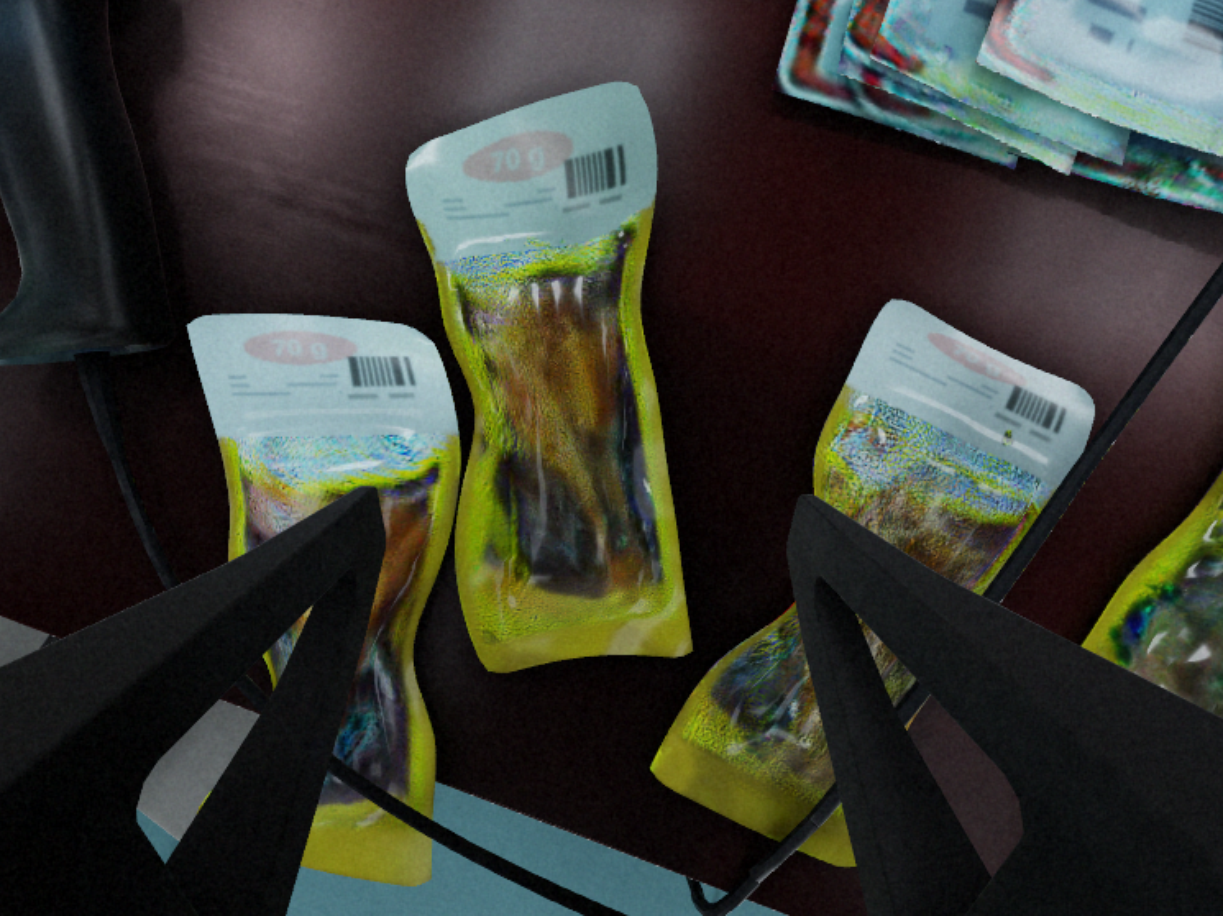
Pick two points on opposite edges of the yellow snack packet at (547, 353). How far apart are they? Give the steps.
Actual span ≈ 17.6 cm
Edges: (525, 105), (575, 657)
Span in the image = √((575 - 525)² + (657 - 105)²) = 554 px
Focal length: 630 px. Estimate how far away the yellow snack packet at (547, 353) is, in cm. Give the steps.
Depth = focal length · actual span / span in the image = 630 · 17.6 / 554 = 20.0 cm
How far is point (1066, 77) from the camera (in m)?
0.188
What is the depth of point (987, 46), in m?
0.185
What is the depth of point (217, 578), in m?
0.076
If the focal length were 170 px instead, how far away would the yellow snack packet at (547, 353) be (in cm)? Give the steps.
Depth = focal length · actual span / span in the image = 170 · 17.6 / 554 = 5.4 cm
